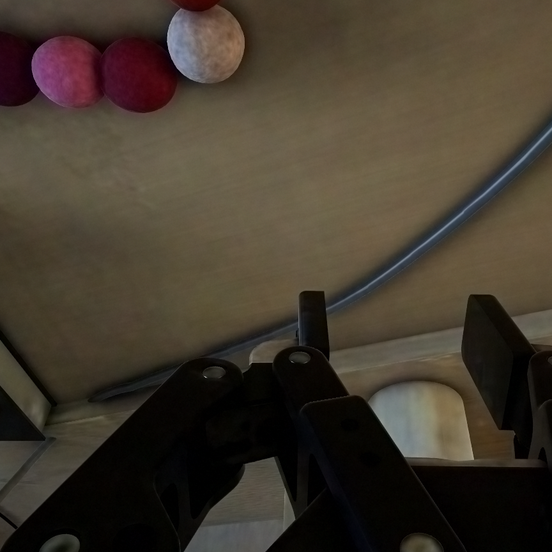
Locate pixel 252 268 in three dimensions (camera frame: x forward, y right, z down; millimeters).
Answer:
(312, -13, -4)

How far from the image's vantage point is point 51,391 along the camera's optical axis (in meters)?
0.424

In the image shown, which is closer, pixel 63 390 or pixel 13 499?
pixel 63 390

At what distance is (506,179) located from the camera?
0.250m

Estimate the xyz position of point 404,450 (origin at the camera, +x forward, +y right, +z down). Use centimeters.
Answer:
(32.4, 7.4, 10.0)

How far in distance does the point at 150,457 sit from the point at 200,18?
0.502 ft

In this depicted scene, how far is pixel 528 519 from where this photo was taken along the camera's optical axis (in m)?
0.083

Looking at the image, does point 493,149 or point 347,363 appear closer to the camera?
point 493,149

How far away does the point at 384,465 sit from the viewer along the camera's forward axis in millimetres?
85

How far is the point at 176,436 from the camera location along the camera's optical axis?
99 mm

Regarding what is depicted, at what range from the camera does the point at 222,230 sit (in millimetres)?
293

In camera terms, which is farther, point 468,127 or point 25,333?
point 25,333

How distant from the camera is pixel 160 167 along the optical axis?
0.868 feet

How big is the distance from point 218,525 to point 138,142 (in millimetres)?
444

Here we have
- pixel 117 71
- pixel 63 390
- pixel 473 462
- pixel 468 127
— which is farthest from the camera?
pixel 63 390

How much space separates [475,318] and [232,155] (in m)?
0.142

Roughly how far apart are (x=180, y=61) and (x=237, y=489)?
401mm

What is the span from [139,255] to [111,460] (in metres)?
0.226

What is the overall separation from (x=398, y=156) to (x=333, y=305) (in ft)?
0.338

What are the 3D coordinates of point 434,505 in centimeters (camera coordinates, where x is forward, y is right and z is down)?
(7.7, 2.2, 3.2)

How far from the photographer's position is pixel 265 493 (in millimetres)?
504

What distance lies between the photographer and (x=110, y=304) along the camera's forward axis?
1.125ft

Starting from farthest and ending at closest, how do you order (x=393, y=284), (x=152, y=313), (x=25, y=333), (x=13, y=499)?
(x=13, y=499)
(x=25, y=333)
(x=152, y=313)
(x=393, y=284)
